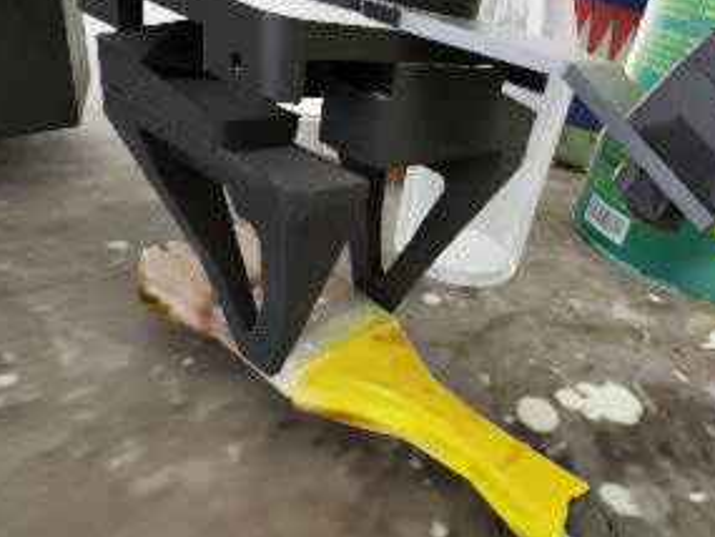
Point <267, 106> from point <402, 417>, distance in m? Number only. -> 0.088
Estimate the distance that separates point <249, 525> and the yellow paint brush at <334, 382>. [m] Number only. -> 0.043
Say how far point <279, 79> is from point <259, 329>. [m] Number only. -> 0.079
